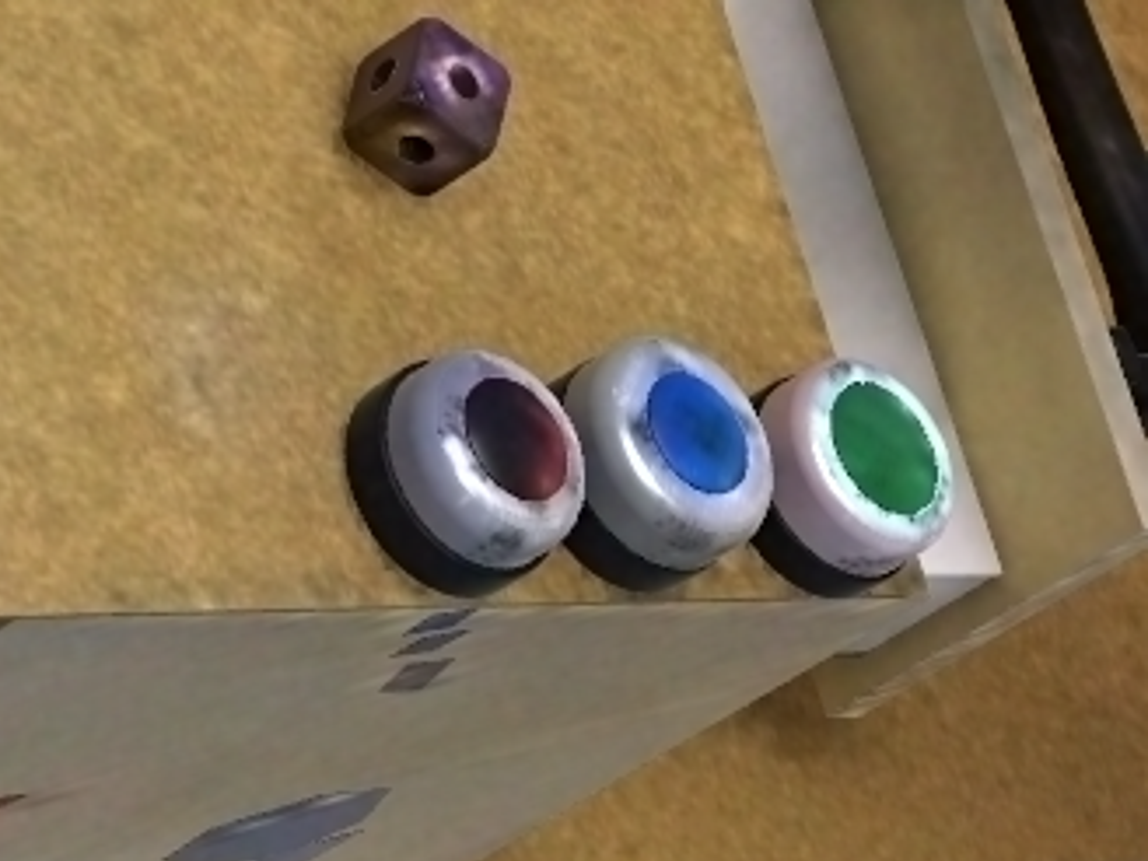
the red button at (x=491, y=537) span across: 0.07 m
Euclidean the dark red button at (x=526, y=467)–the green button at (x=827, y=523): 0.14 m
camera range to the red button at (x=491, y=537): 2.28 m
